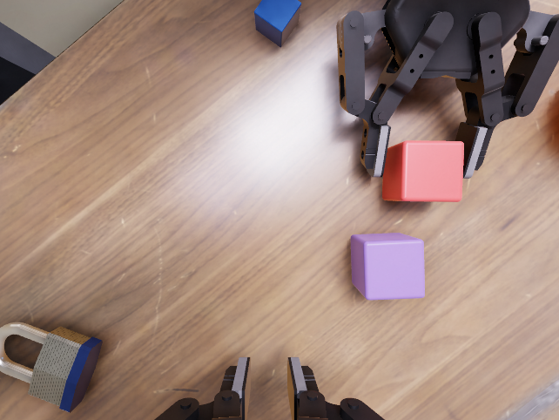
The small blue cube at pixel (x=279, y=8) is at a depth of 8.9 inches.
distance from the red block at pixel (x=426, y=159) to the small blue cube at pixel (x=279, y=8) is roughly 5.9 inches
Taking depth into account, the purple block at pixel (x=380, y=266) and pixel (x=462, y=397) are 6.0 inches apart.
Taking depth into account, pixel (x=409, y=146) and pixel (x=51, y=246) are 11.4 inches apart.
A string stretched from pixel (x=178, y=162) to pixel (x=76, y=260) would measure 4.7 inches.
